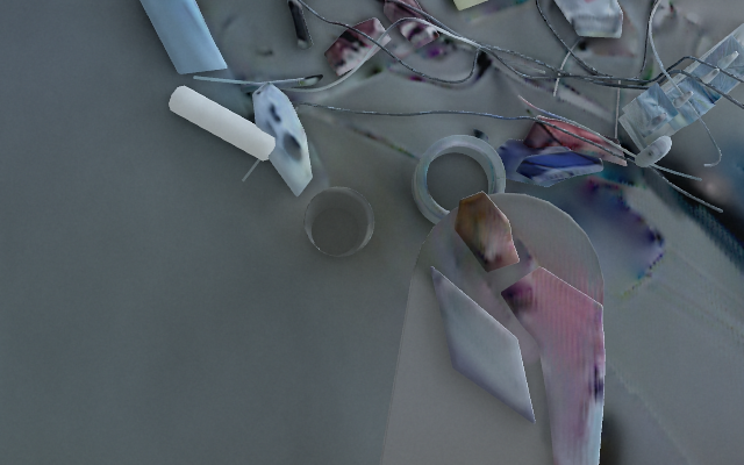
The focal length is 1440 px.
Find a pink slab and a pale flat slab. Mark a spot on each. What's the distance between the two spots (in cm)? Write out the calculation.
Pink slab: pixel (562, 340), depth ≈ 147.9 cm
Pale flat slab: pixel (471, 333), depth ≈ 147.0 cm
Gap in the image plane ≈ 9.4 cm
Depth gap = 147.9 - 147.0 = 0.9 cm
Total distance = √(gap in the image plane² + depth gap²) = √(9.4² + 0.9²) = 9.4 cm
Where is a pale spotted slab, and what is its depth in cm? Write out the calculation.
Location: (265, 142)
Opposite edges: (235, 146), (275, 87)
Apparent size = √((275 - 235)² + (146 - 87)²) = 71 px
Actual size ≈ 8.1 cm
Distance from the camera = focal length × actual size / apparent size = 1440 × 8.1 / 71 = 164.3 cm
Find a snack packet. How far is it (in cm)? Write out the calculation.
Location: (342, 50)
Opposite edges: (335, 40), (359, 62)
Apparent size = √((359 - 335)² + (62 - 40)²) = 33 px
Actual size ≈ 3.7 cm
Distance from the camera = focal length × actual size / apparent size = 1440 × 3.7 / 33 = 161.5 cm
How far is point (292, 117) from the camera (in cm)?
162.0
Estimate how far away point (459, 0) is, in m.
1.671
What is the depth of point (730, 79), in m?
1.604
